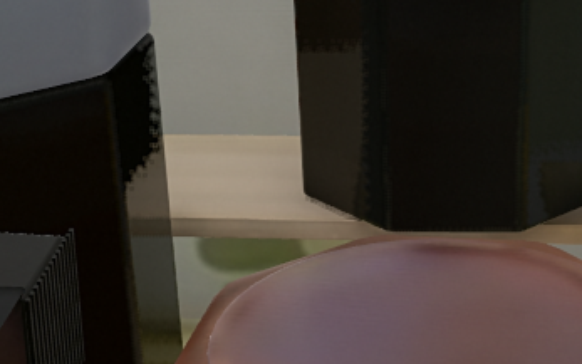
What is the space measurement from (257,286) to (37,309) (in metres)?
0.065

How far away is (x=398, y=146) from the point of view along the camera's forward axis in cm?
26.5

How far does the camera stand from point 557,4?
25.6 cm

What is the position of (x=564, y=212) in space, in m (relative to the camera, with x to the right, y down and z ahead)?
(0.060, 0.007, 0.276)

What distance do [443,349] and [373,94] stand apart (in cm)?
9.9

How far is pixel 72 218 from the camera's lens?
228mm

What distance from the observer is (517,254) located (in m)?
0.200

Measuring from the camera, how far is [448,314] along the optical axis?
18.3cm

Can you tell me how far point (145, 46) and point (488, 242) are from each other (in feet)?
0.261

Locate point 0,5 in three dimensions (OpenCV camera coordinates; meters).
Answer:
(-0.046, -0.028, 0.209)

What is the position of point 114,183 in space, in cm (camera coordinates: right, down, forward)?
(-3.1, 0.0, 23.1)

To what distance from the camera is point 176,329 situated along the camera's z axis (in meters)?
0.270

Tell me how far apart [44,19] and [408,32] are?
0.076 m

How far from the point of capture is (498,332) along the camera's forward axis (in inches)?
6.96

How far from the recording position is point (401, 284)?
0.632ft

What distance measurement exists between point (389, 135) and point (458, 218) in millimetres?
24

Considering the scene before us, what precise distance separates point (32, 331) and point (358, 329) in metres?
0.060

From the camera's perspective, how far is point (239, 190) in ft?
0.988
